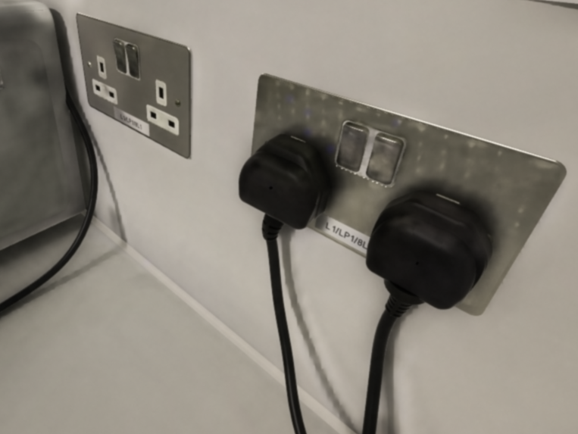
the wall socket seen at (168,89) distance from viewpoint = 26.1cm
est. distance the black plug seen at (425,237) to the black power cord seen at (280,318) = 12.5cm
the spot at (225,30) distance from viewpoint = 21.2cm
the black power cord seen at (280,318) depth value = 26.9cm
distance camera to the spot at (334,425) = 32.4cm
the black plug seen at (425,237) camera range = 18.1cm
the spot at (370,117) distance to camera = 18.9cm
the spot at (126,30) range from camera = 25.7cm
